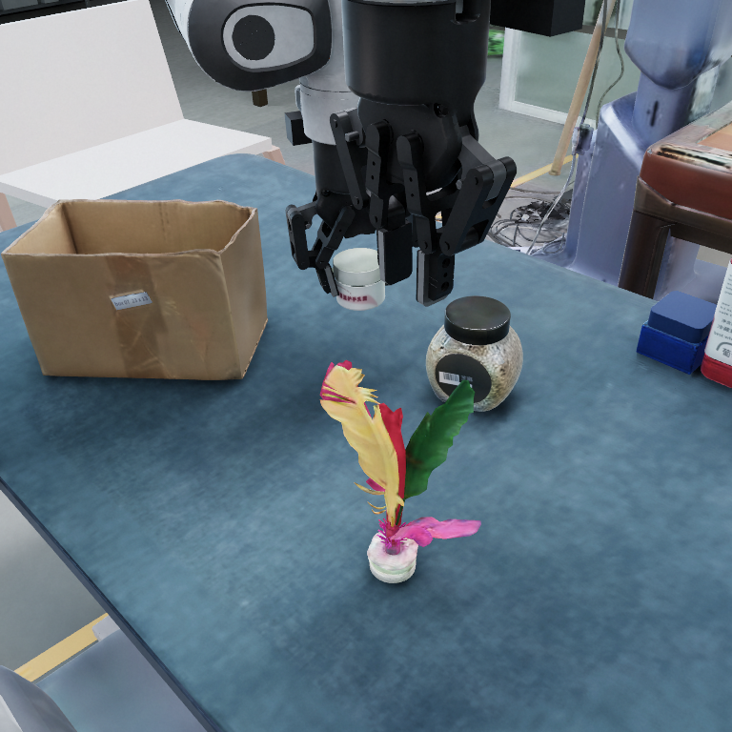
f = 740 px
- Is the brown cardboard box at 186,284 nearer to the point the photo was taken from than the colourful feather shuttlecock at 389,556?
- no
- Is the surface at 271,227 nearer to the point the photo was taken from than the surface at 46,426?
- no
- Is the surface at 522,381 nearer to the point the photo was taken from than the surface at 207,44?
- no
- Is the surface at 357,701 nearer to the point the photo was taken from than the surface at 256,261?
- yes
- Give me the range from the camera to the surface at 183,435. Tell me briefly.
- Roughly 75.3 cm from the viewpoint.
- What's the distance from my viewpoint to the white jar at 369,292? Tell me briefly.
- Estimated at 75.6 cm.
